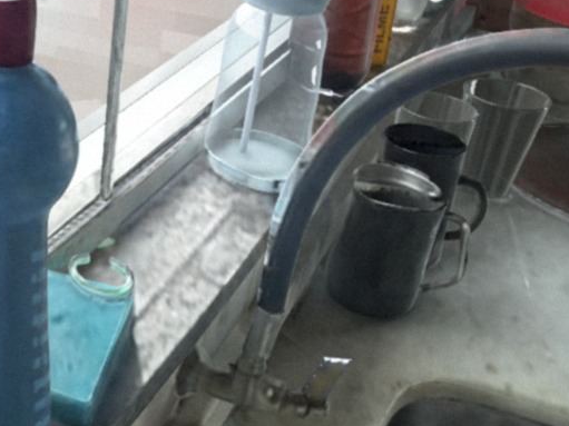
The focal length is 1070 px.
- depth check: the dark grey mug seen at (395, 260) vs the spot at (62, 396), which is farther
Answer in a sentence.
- From the camera's viewpoint, the farther of the dark grey mug seen at (395, 260) and the spot at (62, 396) is the dark grey mug seen at (395, 260).
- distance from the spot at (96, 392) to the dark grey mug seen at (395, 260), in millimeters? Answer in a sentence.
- Between the spot at (96, 392) and the dark grey mug seen at (395, 260), the distance is 469 millimetres.
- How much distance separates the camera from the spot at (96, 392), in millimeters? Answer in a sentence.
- Seen from the camera, the spot at (96, 392) lies at a depth of 557 millimetres.
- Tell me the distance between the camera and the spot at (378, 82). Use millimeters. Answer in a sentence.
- The depth of the spot at (378, 82) is 607 millimetres.
